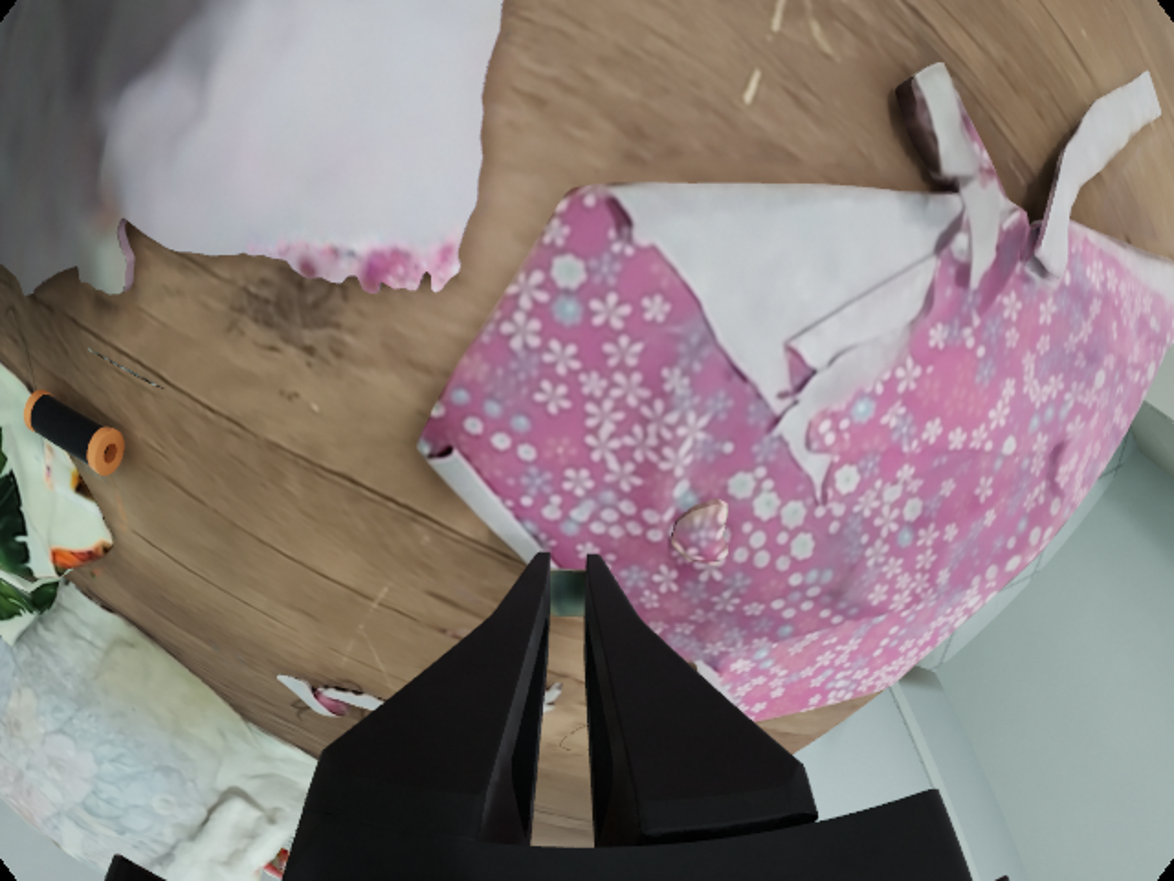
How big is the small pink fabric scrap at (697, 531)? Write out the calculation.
Real size ≈ 1.5 cm
Opposite edges: (673, 531), (722, 531)
Size in pixels = 722 - 673 = 49 px
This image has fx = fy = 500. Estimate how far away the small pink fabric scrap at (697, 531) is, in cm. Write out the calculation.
Distance = focal length · real size / size in pixels = 500 · 1.5 / 49 = 15.3 cm
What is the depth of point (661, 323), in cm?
12.3
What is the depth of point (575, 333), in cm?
12.4
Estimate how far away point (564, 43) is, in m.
0.09
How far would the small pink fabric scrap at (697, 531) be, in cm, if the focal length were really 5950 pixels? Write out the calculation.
Distance = focal length · real size / size in pixels = 5950 · 1.5 / 49 = 182.1 cm
